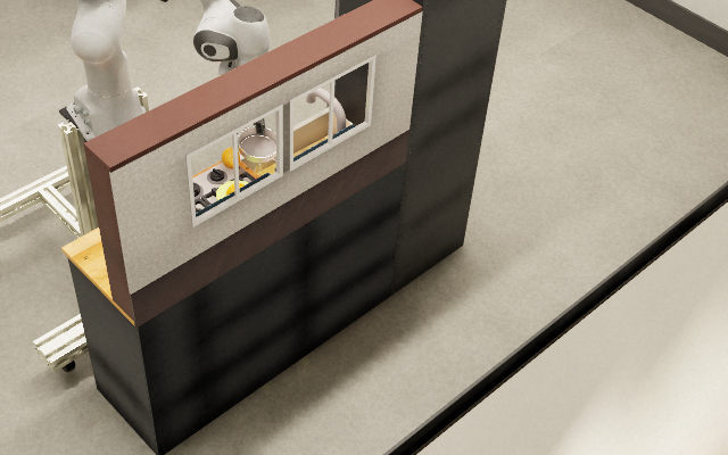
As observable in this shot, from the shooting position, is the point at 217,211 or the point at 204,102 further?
the point at 217,211

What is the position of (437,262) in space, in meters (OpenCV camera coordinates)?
(0.231, 0.109, 3.300)

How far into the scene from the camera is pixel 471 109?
2.90 m

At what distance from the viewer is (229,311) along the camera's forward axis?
2.61m

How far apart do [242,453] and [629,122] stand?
6.341 feet

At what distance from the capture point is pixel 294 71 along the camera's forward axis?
225.5cm

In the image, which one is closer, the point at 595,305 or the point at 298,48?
the point at 298,48

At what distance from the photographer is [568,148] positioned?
3.72 m

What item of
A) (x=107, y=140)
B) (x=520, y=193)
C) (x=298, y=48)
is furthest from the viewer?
(x=520, y=193)

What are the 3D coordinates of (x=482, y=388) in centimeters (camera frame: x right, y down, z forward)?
(33.1, 44.8, 292.0)

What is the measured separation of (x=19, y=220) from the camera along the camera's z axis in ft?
10.99

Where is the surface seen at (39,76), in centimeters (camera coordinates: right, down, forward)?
(-119.4, -55.4, 385.5)

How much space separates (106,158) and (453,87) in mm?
1057

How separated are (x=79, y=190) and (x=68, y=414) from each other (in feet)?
2.03

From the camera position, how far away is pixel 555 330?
3080mm

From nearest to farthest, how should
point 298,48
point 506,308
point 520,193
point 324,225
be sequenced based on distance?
1. point 298,48
2. point 324,225
3. point 506,308
4. point 520,193

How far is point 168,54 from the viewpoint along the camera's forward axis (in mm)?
3987

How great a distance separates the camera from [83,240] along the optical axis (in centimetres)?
252.7

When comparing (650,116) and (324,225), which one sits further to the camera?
(650,116)

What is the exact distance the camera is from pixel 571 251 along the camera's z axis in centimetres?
336.9

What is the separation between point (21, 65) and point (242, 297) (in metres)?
1.79

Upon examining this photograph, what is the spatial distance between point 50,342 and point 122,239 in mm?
805

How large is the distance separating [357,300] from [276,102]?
0.95 meters
